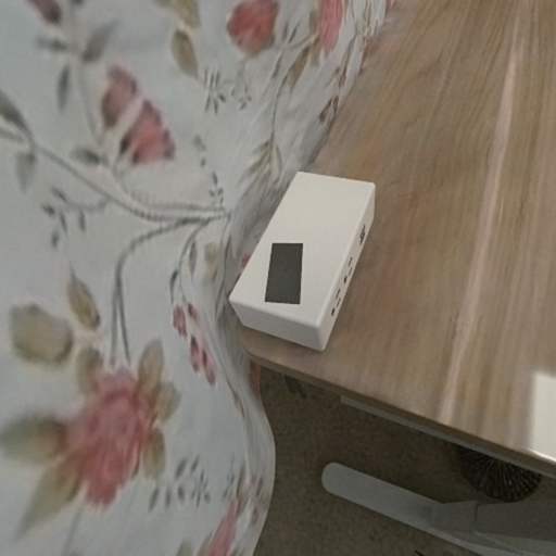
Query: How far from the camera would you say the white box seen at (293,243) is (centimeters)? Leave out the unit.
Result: 28.1
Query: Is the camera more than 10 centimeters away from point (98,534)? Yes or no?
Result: yes
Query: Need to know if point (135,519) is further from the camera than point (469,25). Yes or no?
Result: no
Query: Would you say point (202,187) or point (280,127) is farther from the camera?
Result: point (280,127)
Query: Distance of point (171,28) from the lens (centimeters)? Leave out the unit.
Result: 20.3
